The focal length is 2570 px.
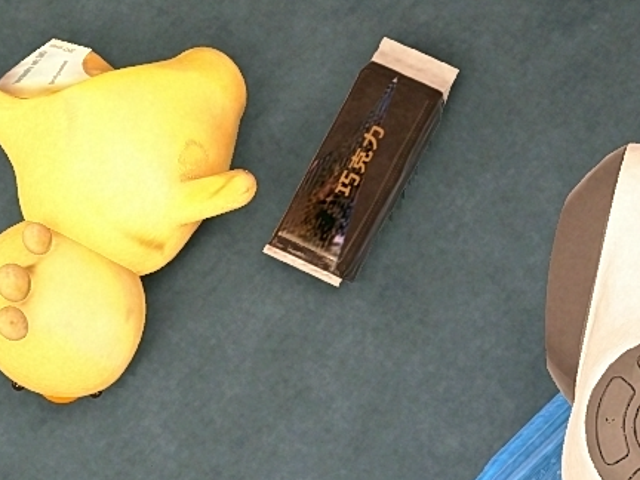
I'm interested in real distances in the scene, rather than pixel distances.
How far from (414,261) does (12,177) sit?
232mm

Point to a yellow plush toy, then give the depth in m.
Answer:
(76, 305), 1.323 m

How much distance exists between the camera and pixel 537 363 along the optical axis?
137.6 cm

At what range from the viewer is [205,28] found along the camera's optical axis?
1459 mm

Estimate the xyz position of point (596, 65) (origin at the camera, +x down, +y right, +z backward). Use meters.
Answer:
(-0.097, 0.153, -1.426)

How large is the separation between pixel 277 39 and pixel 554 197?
0.601 ft

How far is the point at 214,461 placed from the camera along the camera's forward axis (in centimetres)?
137.9

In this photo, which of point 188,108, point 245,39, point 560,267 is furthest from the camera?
point 245,39

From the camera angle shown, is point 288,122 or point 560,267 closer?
point 560,267

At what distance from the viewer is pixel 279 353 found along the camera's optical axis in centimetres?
139.4

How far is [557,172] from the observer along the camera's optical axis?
1.409 metres

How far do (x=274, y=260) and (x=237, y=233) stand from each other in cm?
2.6

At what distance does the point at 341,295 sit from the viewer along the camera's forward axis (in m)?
1.400

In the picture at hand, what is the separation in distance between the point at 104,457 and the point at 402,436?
0.528 feet

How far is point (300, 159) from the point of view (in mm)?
1428

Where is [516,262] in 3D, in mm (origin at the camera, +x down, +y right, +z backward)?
(12, 107, -1395)

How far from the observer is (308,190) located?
138.3cm

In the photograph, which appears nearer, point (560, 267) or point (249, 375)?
point (560, 267)

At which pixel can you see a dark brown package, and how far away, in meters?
(380,120), 1.390 meters
